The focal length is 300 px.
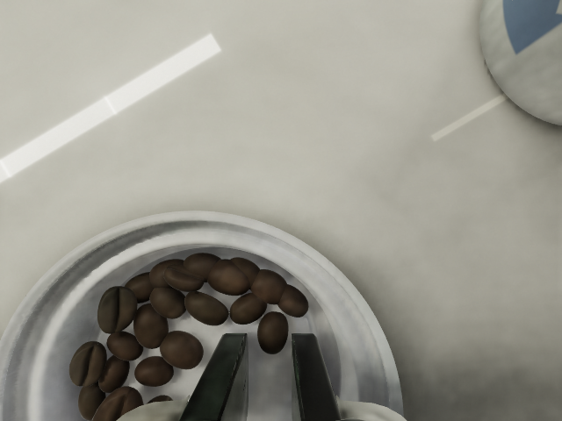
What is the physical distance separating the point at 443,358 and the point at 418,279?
0.078ft

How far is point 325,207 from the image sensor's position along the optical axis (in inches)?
3.39

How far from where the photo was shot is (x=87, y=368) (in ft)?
0.25

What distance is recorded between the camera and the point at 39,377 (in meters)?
0.07

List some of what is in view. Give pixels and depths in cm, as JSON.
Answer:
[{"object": "coffee bean", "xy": [189, 348], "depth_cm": 7.6}]

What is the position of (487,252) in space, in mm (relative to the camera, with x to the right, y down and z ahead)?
(60, 12, 86)

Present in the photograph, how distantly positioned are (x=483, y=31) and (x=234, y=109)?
0.242 ft

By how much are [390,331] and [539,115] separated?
7.4 cm

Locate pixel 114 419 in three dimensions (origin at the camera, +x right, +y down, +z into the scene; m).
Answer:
(-0.040, 0.050, 0.072)

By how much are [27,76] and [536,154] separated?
0.15m

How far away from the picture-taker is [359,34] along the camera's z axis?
8.7 cm

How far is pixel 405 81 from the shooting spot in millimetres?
86

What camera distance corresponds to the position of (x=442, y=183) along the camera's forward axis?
3.39 inches

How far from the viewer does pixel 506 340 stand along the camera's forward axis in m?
0.09

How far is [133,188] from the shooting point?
0.09 meters
